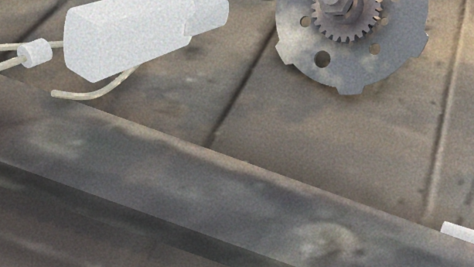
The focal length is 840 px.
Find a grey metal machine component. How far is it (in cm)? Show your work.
Location: (356, 25)
Opposite edges: (276, 9), (428, 9)
Apparent size = 428 - 276 = 152 px
True size ≈ 10.2 cm
Depth = focal length · true size / apparent size = 840 · 10.2 / 152 = 56.4 cm
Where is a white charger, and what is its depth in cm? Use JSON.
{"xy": [98, 28], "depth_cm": 44.4}
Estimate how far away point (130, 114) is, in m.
0.486
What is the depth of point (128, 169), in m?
0.427
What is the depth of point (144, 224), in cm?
41.1
